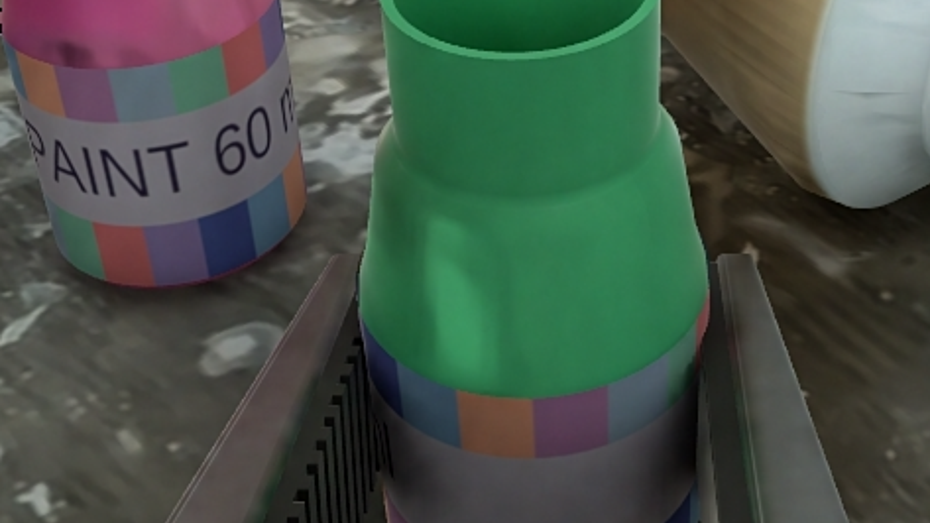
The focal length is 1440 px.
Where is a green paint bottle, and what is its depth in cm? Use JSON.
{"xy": [549, 126], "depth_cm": 13.7}
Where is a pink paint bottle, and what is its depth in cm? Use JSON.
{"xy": [132, 191], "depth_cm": 21.2}
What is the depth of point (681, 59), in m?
0.282
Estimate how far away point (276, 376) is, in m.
0.152
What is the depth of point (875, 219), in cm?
24.1
